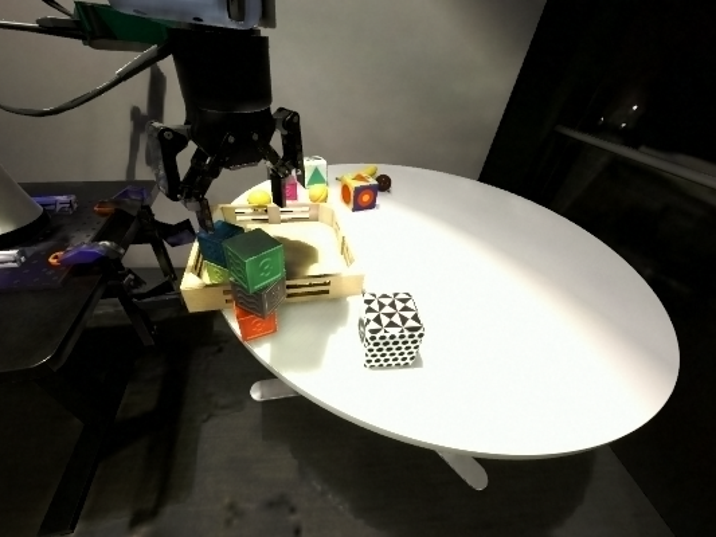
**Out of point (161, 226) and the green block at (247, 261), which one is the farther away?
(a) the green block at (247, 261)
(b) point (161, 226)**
b

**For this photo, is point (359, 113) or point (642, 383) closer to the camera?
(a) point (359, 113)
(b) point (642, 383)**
b

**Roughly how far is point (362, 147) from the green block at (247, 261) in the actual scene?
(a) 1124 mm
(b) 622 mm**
a

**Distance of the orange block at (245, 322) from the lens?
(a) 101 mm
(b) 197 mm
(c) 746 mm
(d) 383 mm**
d

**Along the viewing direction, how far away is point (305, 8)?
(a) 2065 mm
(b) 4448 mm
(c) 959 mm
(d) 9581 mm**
c

